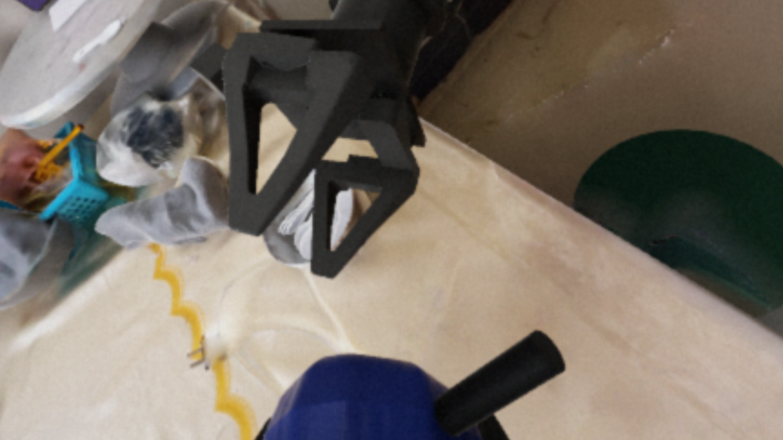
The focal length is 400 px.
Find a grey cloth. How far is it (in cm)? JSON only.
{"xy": [9, 268], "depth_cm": 47.6}
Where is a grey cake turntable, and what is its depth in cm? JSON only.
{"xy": [146, 55], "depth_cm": 55.6}
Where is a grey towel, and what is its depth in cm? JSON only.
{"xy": [197, 213], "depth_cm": 41.7}
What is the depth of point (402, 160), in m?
0.236
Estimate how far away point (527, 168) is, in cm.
114.3
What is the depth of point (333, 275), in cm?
22.1
